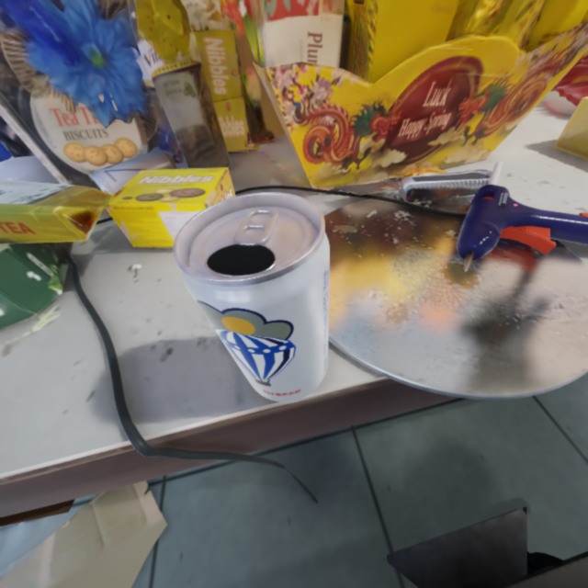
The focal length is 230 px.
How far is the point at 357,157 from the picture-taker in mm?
301

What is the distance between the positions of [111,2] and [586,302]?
2.020 feet

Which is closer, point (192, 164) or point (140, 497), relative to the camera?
point (192, 164)

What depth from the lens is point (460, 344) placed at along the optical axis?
158 mm

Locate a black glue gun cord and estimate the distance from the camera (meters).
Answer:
(460, 216), 0.251 meters

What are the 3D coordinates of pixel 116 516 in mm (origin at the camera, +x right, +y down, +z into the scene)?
(-334, 418, 431)

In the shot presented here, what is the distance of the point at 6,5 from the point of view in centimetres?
25.5

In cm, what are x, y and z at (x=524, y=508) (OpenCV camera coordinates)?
(30.7, 28.7, 30.7)

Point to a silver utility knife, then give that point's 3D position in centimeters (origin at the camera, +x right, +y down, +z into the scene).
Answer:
[465,186], at (20.4, -12.7, 27.3)

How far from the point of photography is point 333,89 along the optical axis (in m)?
0.230

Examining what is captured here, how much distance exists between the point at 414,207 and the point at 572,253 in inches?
5.52

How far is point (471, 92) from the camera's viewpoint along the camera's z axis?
0.863ft

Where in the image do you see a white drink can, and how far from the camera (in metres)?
[259, 315], 0.075 metres

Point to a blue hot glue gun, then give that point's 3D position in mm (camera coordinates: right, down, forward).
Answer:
(481, 231), at (160, -53, 196)

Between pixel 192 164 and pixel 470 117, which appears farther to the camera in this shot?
pixel 192 164

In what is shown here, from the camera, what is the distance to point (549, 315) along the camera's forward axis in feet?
0.543

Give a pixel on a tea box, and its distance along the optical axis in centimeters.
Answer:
[53, 220], 18.0 centimeters

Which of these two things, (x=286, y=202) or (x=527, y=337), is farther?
(x=527, y=337)

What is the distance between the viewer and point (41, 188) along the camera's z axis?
0.204 metres

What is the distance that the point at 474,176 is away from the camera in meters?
0.281

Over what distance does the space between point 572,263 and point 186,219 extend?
358 millimetres

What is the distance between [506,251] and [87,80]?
22.21 inches
